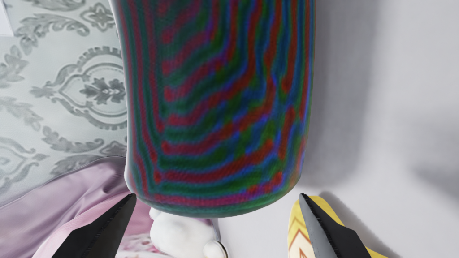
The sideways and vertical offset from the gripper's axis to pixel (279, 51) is 1 inch to the right and 3 inches up.
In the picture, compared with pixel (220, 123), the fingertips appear lower.
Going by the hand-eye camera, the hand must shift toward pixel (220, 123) up.
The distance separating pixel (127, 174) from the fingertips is 3 inches.
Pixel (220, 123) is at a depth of 6 inches.
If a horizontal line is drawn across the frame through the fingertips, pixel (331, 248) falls below it.
